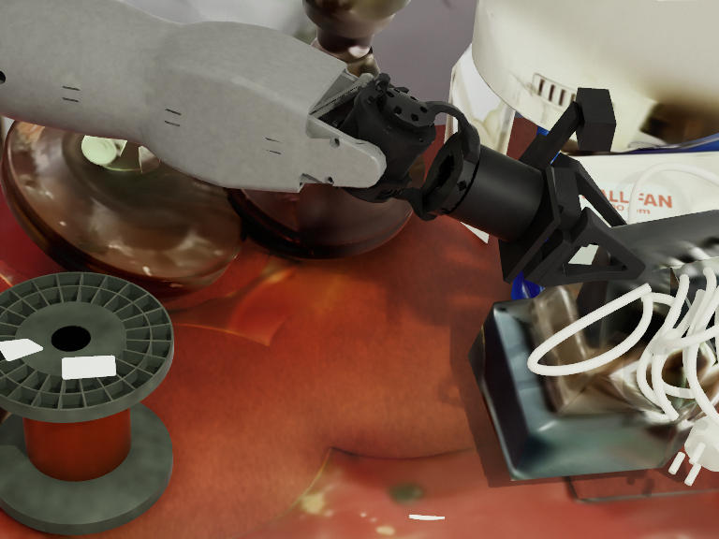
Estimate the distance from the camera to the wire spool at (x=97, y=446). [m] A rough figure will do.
1.2 m
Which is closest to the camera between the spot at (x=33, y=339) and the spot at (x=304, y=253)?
the spot at (x=33, y=339)
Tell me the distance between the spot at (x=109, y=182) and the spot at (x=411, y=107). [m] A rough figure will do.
0.3 m
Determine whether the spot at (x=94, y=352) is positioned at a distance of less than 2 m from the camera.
yes
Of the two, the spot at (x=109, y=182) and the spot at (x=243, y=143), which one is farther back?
the spot at (x=109, y=182)
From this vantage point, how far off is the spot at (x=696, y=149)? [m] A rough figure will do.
1.3 m
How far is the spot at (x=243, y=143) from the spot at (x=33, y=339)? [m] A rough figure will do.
0.2 m
